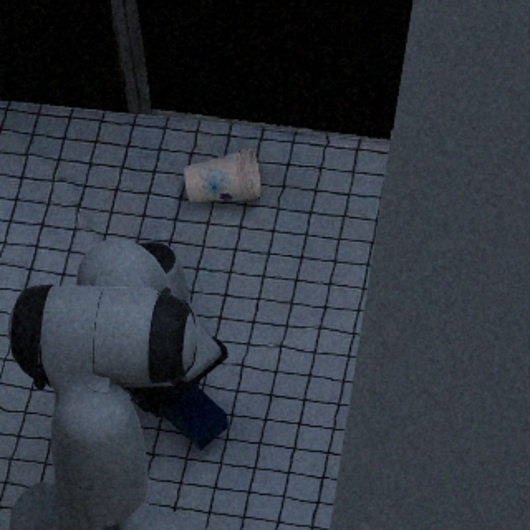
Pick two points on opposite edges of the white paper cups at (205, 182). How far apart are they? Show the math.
True size: about 8.0 cm
Edge pixels: (185, 186), (239, 176)
Size in the image = sqrt((239 - 185)^2 + (186 - 176)^2) = 55 px
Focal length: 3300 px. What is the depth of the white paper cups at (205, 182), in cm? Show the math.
Depth = focal length * true size / size in the image = 3300 * 8.0 / 55 = 480.0 cm
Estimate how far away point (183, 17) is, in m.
5.207
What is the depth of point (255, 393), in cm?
452.9
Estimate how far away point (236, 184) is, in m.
4.648
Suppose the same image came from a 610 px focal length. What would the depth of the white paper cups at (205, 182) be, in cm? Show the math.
Depth = focal length * true size / size in the image = 610 * 8.0 / 55 = 88.7 cm
